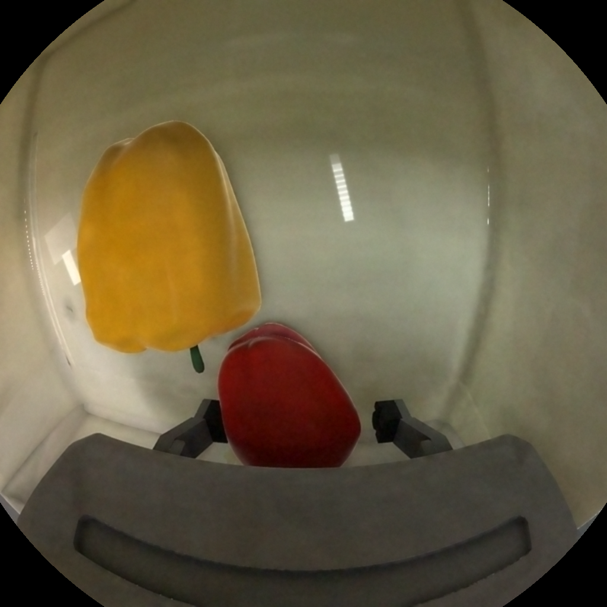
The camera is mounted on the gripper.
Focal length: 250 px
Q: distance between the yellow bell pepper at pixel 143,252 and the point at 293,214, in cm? 7.4 cm.
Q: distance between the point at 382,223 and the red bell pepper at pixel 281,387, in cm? 9.0 cm.
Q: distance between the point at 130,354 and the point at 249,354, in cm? 10.7 cm.
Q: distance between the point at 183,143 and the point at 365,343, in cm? 13.1 cm.
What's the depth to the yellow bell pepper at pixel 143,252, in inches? 2.3 in.
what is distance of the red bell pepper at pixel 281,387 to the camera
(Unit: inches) 3.9 in.
